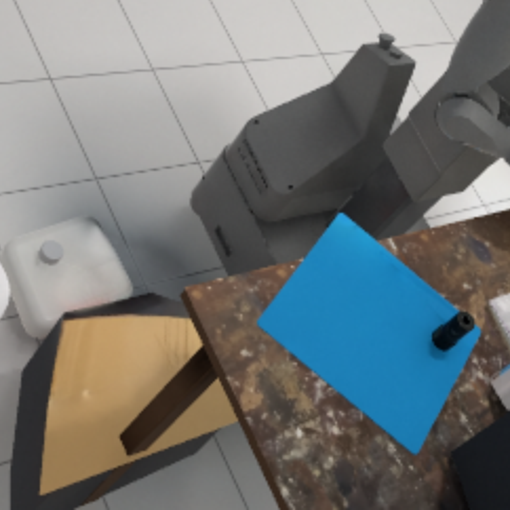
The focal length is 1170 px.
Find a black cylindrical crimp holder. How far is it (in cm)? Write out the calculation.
Position in the image: (447, 334)
Edge pixels: (434, 345), (471, 317)
Span in the image = sqrt((471 - 434)^2 + (345 - 317)^2) = 46 px
Actual span ≈ 8.7 cm
Distance from the camera = focal length * actual span / span in the image = 1170 * 8.7 / 46 = 221.3 cm
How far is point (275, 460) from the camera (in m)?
1.805
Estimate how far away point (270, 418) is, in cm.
184.4
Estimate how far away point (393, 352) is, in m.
2.051
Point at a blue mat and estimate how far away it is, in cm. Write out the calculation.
Position in the image: (338, 291)
Edge pixels: (298, 267), (448, 392)
Span in the image = sqrt((448 - 298)^2 + (392 - 267)^2) = 195 px
Actual span ≈ 34.5 cm
Distance from the camera = focal length * actual span / span in the image = 1170 * 34.5 / 195 = 207.0 cm
